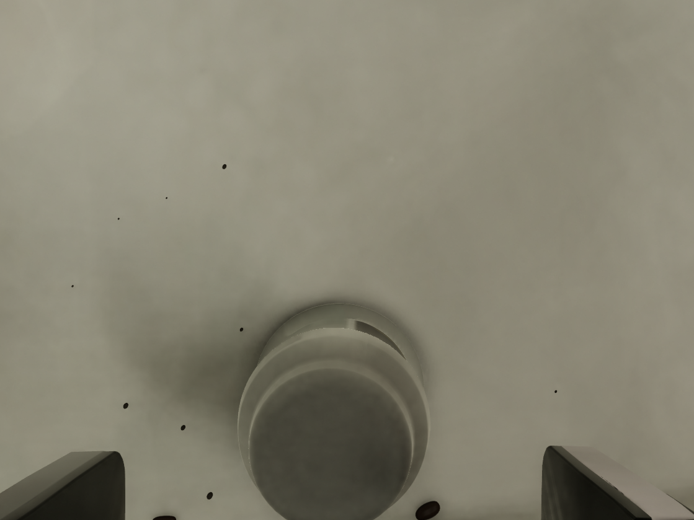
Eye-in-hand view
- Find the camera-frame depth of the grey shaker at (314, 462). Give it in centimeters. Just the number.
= 12.6
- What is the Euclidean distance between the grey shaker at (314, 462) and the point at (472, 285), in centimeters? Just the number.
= 8.6
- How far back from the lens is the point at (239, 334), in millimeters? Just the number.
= 198
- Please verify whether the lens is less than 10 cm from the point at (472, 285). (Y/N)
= N
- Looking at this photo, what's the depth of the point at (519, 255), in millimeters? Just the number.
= 197
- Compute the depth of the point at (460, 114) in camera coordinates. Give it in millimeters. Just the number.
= 198
